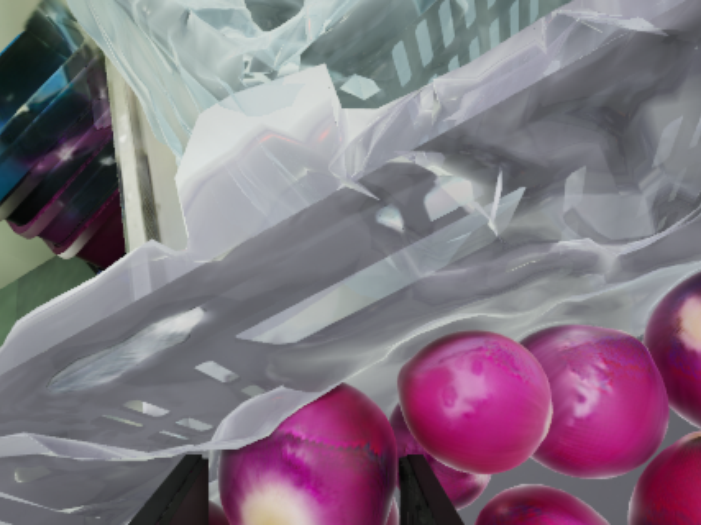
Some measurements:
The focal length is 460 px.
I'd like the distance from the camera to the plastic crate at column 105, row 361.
14.5 cm
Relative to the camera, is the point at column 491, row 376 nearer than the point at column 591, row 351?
yes
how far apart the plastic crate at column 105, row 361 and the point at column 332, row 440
8.2 cm
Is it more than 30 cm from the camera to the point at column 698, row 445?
no
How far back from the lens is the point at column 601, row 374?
21.3 cm
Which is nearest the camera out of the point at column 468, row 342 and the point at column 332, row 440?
the point at column 332, row 440
